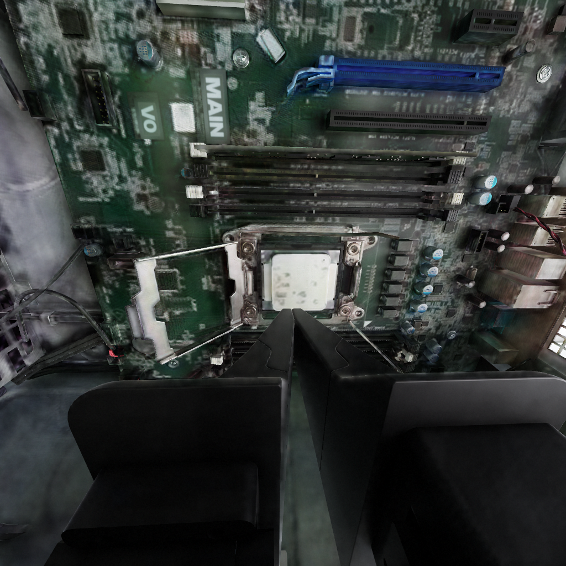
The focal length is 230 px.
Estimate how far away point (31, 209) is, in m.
0.150
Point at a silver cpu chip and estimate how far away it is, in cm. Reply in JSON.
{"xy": [300, 279], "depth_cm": 15.9}
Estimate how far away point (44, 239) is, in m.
0.158
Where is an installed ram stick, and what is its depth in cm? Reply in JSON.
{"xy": [287, 151], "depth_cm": 10.9}
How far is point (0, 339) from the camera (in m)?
0.173
